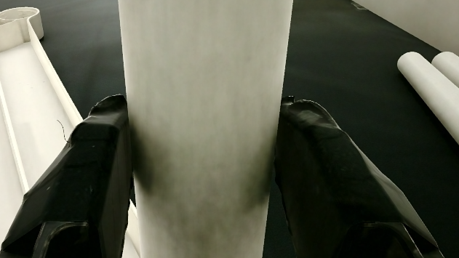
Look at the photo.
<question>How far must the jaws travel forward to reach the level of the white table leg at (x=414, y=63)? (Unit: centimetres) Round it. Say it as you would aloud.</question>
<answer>Twenty-eight centimetres</answer>
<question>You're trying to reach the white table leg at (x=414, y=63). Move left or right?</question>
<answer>Right</answer>
